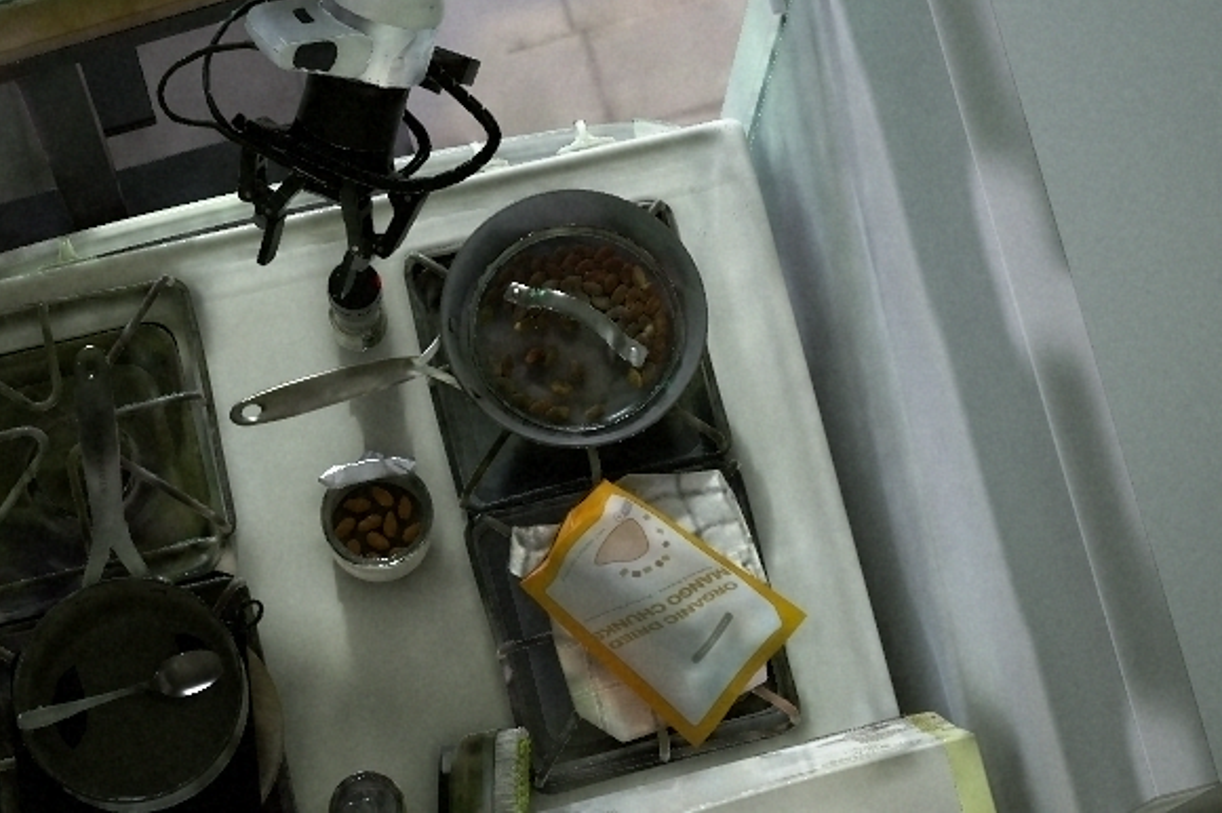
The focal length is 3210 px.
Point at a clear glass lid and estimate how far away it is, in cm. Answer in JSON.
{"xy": [588, 338], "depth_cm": 248.4}
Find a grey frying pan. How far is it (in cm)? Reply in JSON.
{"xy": [472, 253], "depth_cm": 249.4}
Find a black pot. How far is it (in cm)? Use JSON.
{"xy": [156, 752], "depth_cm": 238.6}
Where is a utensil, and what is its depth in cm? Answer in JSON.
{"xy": [184, 672], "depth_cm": 239.9}
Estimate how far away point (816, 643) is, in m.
2.499
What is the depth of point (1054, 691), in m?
2.060
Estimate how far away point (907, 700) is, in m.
2.617
